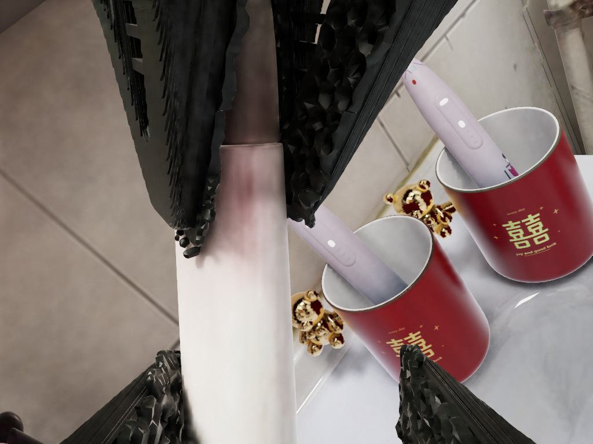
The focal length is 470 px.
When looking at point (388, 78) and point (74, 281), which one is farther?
point (74, 281)

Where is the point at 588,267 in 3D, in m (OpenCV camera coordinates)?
(0.203, 0.032, 0.325)

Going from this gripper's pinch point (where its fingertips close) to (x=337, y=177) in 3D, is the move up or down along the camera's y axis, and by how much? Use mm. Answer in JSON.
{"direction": "up", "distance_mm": 39}

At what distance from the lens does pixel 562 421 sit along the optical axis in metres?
0.360

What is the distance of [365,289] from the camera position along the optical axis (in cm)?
31.2

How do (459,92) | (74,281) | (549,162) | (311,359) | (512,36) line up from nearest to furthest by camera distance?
(549,162)
(74,281)
(311,359)
(459,92)
(512,36)

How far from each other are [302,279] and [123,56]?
0.343 metres

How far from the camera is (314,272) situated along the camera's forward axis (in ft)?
1.348

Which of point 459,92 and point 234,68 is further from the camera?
point 459,92

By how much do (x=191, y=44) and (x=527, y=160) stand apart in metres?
0.355

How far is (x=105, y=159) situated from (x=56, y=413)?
170mm

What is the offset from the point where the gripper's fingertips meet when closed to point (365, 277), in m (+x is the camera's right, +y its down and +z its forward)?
(0.046, 0.005, 0.210)

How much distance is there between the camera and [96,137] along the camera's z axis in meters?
0.303

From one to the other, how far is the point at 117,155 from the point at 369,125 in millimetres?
273

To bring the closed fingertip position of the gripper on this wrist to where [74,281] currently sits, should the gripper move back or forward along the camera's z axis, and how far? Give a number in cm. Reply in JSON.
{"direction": "forward", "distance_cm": 20.6}

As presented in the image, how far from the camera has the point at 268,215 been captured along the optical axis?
0.078 meters

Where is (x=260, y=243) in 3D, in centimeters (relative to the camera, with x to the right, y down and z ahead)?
(-0.6, 0.4, 7.8)

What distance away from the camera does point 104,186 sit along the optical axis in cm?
30.9

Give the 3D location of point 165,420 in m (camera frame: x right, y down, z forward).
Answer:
(-0.023, 0.034, 0.081)

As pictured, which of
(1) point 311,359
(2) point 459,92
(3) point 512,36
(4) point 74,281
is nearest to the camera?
(4) point 74,281

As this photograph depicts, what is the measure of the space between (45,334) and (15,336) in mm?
16

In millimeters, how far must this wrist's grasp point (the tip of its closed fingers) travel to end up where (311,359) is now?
307

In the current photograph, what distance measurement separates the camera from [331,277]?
12.89 inches

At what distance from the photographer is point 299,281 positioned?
40.3cm

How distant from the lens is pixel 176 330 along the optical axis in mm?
347

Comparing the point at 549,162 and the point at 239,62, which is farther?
the point at 549,162

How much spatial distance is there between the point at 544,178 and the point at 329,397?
0.229 metres
